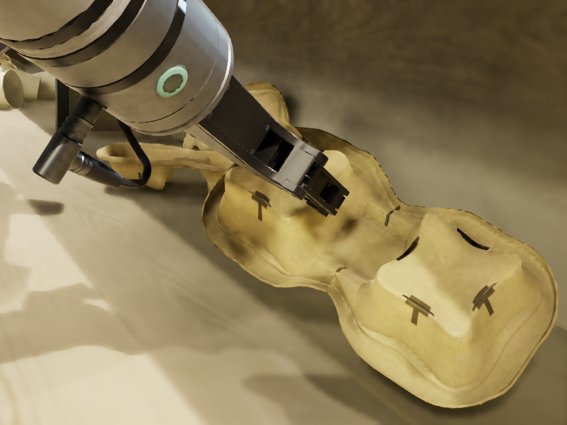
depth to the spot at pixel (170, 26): 23 cm
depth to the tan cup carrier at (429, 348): 36 cm
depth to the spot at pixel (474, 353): 36 cm
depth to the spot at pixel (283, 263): 42 cm
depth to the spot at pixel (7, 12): 19 cm
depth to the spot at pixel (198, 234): 70 cm
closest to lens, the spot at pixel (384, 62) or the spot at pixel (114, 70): the spot at pixel (114, 70)
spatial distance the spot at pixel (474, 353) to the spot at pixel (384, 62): 41 cm
